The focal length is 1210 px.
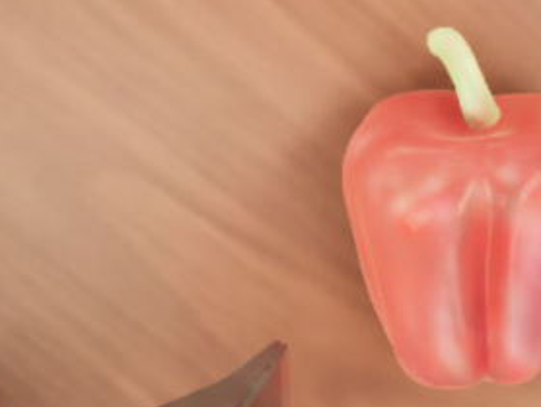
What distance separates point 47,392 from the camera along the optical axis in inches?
11.85

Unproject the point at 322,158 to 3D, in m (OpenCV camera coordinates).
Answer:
(0.012, -0.010, 0.282)

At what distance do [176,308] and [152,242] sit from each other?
17 millimetres

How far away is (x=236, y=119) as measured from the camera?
0.282m

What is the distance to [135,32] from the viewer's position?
0.919 ft

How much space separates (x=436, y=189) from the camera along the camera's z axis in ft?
0.759

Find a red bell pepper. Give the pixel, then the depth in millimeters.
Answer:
(475,289), 239 millimeters

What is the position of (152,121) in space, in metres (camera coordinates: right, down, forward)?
(-0.027, -0.019, 0.284)

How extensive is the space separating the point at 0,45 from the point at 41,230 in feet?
0.143

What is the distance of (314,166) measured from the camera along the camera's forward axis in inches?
11.11

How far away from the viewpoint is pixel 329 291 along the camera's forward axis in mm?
288

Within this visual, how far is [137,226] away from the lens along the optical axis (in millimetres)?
290

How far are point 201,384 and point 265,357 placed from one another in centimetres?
11.7

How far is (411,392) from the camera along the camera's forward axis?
0.291 meters
